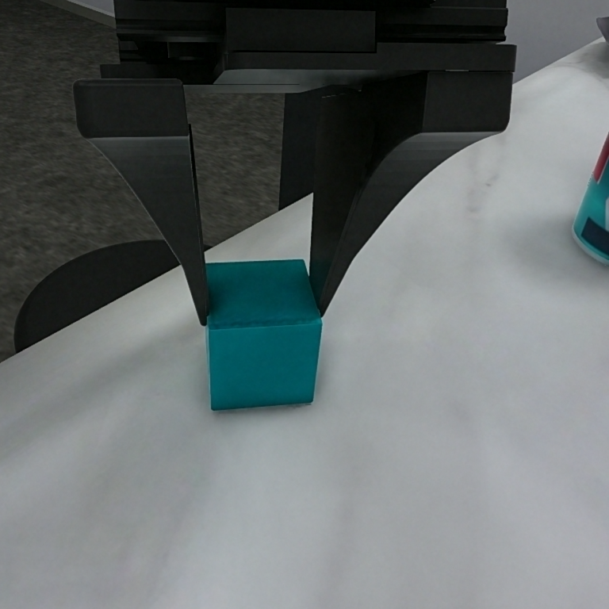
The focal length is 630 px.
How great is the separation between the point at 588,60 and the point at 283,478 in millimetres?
607

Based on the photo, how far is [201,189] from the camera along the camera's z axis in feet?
5.99

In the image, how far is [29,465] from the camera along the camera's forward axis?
21.4 centimetres

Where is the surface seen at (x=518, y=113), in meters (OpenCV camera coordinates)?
(0.174, -0.155, 0.508)

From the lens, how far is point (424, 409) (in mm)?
248

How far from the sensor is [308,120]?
609 mm

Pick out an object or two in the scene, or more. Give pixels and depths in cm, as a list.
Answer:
- teal cube block (261,361): 22.6 cm

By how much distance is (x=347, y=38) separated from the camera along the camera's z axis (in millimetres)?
122

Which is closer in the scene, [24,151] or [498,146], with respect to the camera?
[498,146]

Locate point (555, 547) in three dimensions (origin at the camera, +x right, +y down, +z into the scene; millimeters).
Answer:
(82, 80, 205)

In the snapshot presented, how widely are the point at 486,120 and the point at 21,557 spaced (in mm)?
178

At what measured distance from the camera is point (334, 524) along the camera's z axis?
0.674ft

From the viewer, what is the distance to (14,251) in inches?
59.87

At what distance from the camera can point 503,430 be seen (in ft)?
0.80

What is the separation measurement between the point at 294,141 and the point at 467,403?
432mm

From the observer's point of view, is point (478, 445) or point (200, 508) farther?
point (478, 445)

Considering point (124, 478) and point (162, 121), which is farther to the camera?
point (124, 478)
